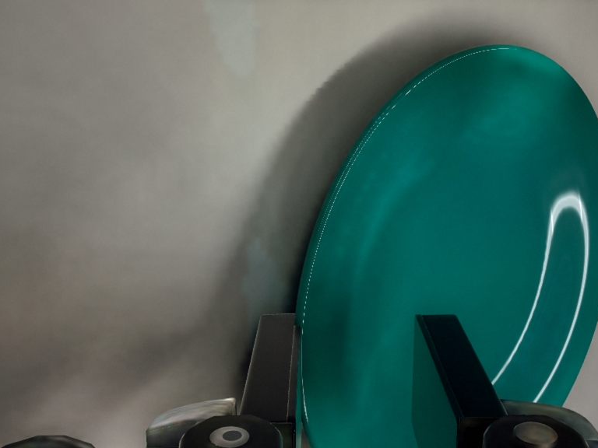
distance from camera to the spot at pixel (99, 270)? I need it in m.
Maybe 0.104 m.
Can you tell how far the spot at pixel (568, 131) is from the camera? I need it in m.
Roughly 0.157 m from the viewpoint.
In this picture, how far from the camera is the spot at pixel (315, 411)? I need it in m.
0.121 m or so.
Quick one: depth of the spot at pixel (436, 237)? I need it in m.
Somewhere near 0.144 m.
depth of the spot at pixel (156, 435)
I need it in m.
I'd say 0.089 m.
